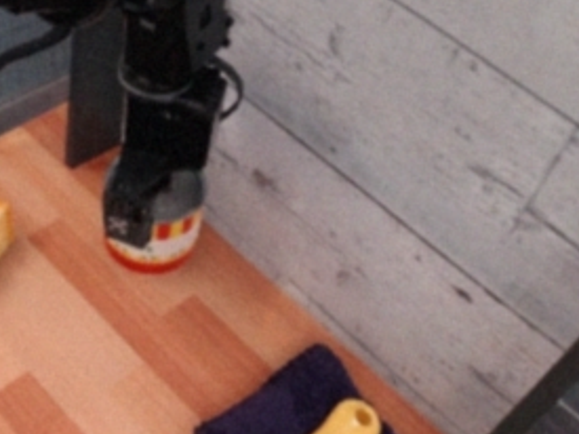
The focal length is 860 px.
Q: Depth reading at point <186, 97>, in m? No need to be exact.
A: 0.42
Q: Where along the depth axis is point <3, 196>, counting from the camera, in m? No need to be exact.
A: 0.57
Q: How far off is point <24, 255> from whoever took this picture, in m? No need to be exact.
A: 0.54
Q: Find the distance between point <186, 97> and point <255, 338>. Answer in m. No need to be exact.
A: 0.18
